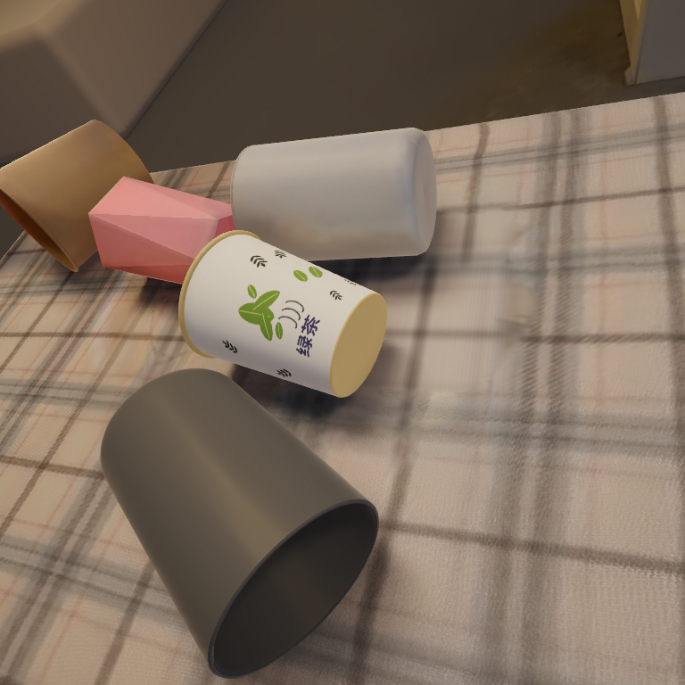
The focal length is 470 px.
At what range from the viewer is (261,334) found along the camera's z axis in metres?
0.215

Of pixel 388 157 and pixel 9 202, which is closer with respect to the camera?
pixel 388 157

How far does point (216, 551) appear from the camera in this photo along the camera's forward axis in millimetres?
142

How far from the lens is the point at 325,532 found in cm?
20.2

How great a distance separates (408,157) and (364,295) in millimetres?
77

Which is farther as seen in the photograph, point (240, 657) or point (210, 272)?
point (210, 272)

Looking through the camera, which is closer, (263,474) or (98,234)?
(263,474)

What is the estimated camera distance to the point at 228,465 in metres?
0.160

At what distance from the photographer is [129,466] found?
17.6 centimetres

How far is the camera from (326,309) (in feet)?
0.677

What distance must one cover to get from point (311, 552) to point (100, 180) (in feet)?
1.028

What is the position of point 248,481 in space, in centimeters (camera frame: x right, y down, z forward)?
(-3.1, 4.5, 15.5)

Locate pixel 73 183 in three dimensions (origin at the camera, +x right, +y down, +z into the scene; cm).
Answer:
(-19.7, -11.7, 34.6)

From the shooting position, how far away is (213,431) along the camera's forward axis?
0.568 ft

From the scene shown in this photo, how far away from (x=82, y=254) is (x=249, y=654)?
1.047 ft

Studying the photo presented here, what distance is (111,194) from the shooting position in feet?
1.026

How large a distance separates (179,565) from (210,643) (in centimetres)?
2.5
